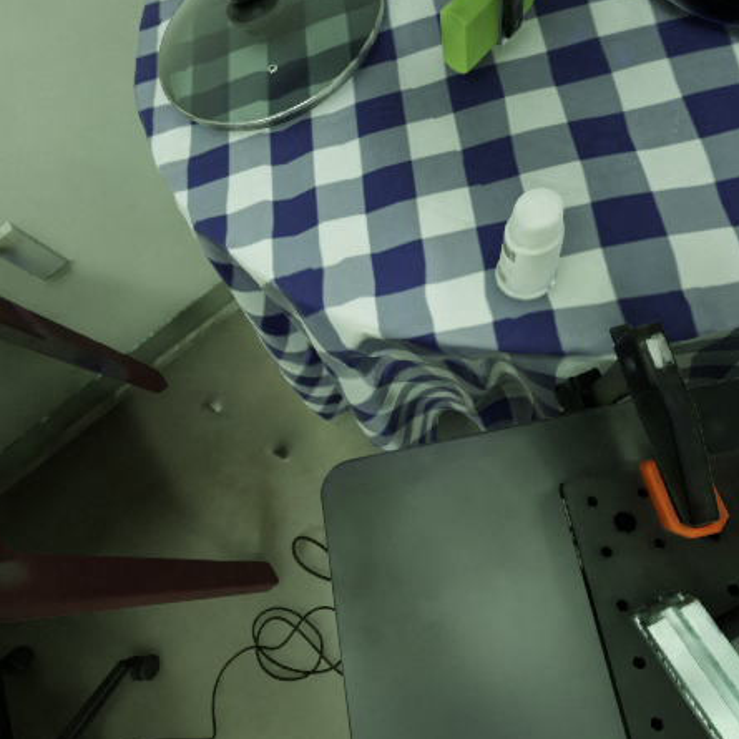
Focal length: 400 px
Prompt: how wide the white shaker is in millimeters? Reply in plain English.
Response: To grasp the white shaker, the gripper must open about 39 millimetres.

Prompt: What length does the white shaker have in millimeters? Reply in plain English.
Response: The estimate for the length of the white shaker is 76 millimetres.

